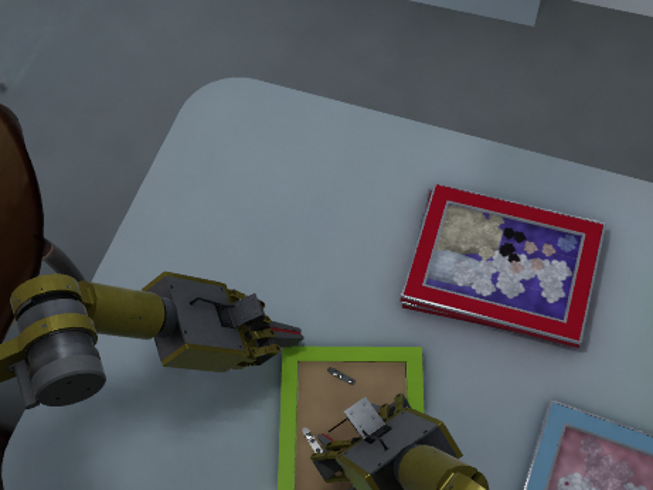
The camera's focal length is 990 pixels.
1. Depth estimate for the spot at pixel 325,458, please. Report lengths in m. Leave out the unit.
1.03
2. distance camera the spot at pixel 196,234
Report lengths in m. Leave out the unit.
1.29
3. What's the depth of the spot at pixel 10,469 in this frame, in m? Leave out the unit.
1.15
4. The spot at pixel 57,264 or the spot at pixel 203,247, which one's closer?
spot at pixel 203,247
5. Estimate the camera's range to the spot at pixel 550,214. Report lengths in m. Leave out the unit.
1.26
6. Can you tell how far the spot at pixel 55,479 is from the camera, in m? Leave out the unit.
1.15
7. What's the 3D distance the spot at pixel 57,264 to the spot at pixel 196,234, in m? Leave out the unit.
0.35
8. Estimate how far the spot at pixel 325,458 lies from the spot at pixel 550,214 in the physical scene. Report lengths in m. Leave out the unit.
0.45
